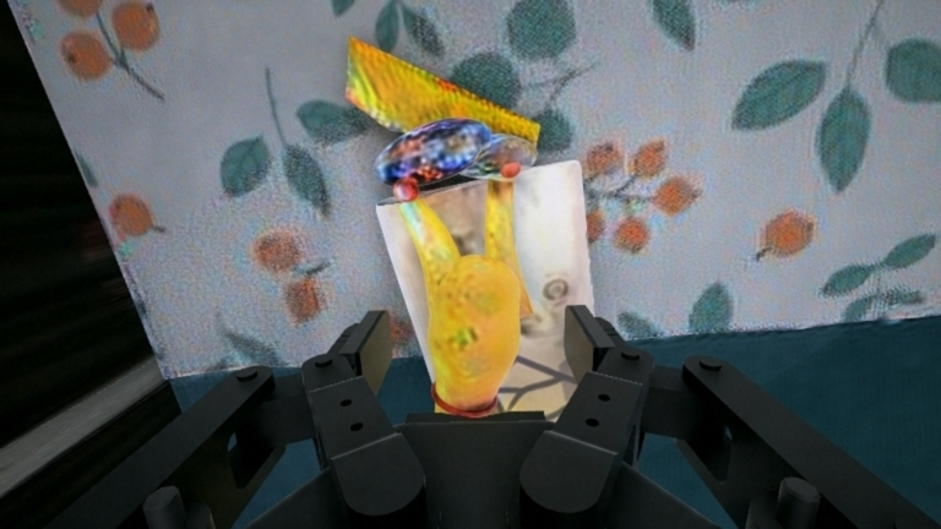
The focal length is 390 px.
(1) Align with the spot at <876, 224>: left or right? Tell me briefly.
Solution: Right for the spot at <876, 224>.
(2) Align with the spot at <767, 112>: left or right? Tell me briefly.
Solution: Right for the spot at <767, 112>.
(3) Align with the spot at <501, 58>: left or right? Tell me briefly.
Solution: Right for the spot at <501, 58>.
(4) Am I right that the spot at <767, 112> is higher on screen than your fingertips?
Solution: Yes.
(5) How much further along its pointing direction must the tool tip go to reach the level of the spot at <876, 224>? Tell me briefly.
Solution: Still 2.5 inches.
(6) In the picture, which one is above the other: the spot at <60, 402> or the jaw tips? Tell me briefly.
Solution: The jaw tips appear above the spot at <60, 402> in the picture.
